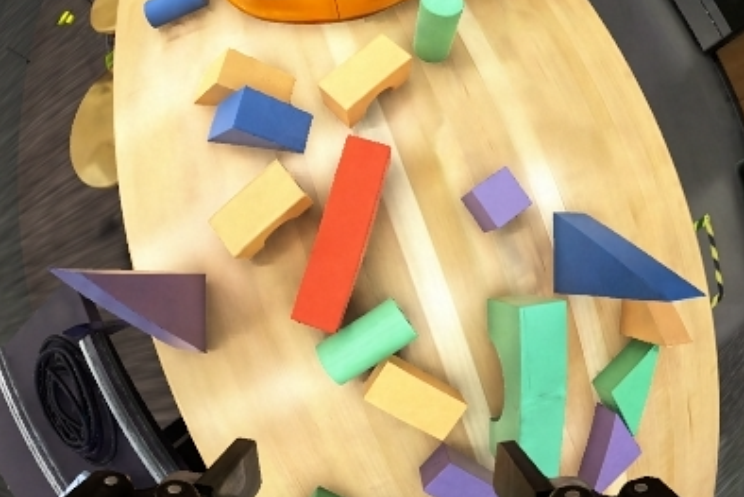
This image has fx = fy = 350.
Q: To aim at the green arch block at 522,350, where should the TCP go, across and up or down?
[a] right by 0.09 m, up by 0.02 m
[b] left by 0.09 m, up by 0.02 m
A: [a]
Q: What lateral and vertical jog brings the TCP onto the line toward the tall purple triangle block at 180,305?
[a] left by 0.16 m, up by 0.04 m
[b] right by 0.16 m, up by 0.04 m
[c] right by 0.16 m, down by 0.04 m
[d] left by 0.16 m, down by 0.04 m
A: [a]
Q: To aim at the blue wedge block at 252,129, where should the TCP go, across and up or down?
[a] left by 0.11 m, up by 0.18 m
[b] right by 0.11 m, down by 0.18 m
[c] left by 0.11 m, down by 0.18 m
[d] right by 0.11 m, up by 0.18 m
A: [a]
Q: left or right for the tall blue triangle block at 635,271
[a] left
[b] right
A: [b]
